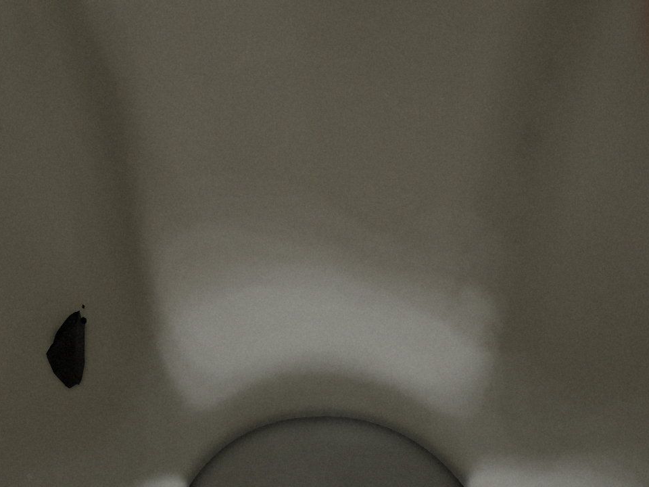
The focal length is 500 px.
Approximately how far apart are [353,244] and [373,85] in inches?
1.08

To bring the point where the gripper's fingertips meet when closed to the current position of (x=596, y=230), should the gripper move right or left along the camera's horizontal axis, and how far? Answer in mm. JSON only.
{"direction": "right", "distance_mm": 32}

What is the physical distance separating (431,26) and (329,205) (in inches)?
1.18

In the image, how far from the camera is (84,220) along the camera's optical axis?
0.203 feet

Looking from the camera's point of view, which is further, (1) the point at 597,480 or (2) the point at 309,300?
(2) the point at 309,300

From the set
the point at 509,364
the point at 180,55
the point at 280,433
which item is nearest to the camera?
the point at 180,55

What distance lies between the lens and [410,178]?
0.08m

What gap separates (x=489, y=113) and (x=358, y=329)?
46 millimetres

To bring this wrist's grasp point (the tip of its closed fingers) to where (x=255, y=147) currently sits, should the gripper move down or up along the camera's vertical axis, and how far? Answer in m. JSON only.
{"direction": "up", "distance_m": 0.032}

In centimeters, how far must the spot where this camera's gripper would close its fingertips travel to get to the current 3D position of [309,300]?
2.3

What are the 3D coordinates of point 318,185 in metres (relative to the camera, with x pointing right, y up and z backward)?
(-0.001, 0.009, -0.079)

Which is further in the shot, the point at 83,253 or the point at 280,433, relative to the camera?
the point at 280,433

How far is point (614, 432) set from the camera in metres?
0.06

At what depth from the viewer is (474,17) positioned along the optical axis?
0.212 feet

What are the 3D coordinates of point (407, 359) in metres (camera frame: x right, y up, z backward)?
(0.016, -0.023, -0.099)

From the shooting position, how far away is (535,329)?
7.7 cm

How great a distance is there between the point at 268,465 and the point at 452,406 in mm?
39

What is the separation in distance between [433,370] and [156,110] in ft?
0.22

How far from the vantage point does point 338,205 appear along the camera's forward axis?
0.08 m

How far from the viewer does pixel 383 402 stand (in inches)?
4.21

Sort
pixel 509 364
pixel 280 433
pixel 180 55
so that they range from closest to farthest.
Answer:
pixel 180 55, pixel 509 364, pixel 280 433

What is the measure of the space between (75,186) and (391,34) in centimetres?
4.5

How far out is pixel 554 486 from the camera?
75 millimetres

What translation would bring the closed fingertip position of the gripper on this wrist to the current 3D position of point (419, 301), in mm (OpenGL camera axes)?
(15, 8, -20)

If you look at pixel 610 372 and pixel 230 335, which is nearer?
pixel 610 372

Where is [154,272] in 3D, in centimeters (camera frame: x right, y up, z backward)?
(-2.6, -0.4, -7.7)

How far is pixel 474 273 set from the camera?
8.4cm
